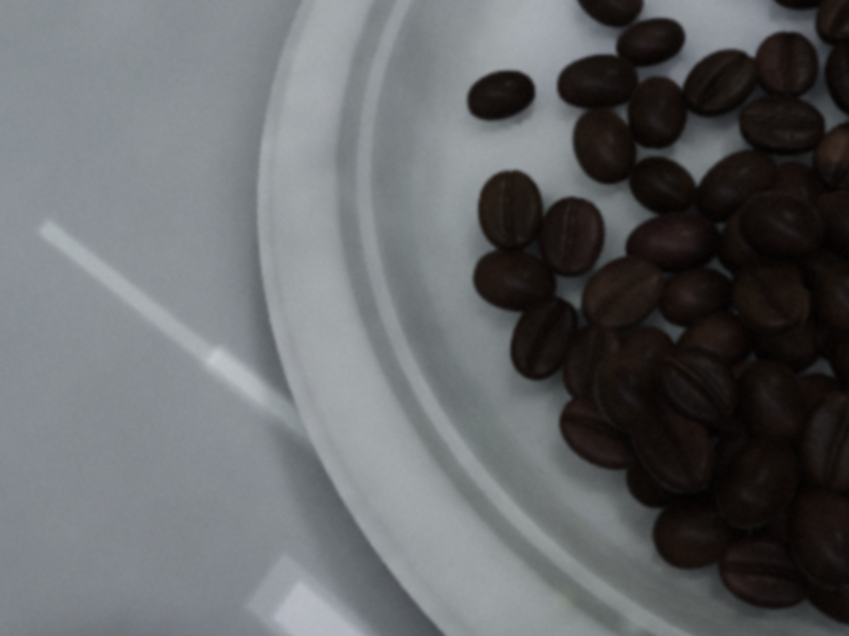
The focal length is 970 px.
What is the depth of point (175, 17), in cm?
15.5
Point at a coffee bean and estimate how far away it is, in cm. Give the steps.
Location: (588, 90)
Edges: (557, 82), (638, 82)
Size in pixels = 638 - 557 = 81 px
True size ≈ 1.1 cm
Depth = focal length · true size / size in pixels = 970 · 1.1 / 81 = 13.2 cm
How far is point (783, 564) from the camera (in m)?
0.102
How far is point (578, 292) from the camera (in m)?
0.124
